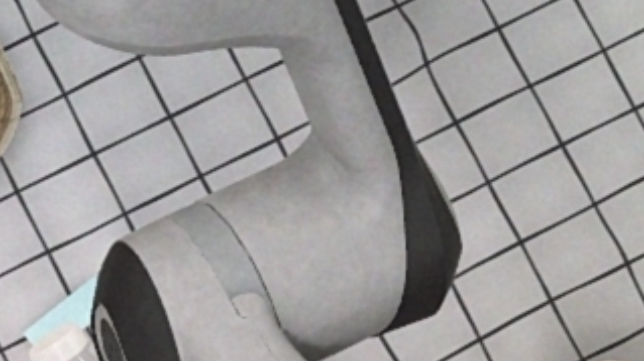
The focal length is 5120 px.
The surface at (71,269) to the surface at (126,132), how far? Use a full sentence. The straight-line distance between the surface at (71,269) and the surface at (126,132) is 0.08 meters.
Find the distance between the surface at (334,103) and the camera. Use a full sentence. The z-distance from the camera to the surface at (334,103) is 2.40 meters.
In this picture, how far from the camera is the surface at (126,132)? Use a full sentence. By my estimate, the surface at (126,132) is 2.85 meters from the camera.
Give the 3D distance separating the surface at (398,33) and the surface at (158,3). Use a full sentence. distance from the surface at (398,33) to the surface at (158,3) is roughly 0.60 meters
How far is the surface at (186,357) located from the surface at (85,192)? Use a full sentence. A string stretched from the surface at (186,357) to the surface at (85,192) would measure 0.44 meters.
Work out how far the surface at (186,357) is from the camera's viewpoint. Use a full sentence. The surface at (186,357) lies at roughly 2.42 meters from the camera.
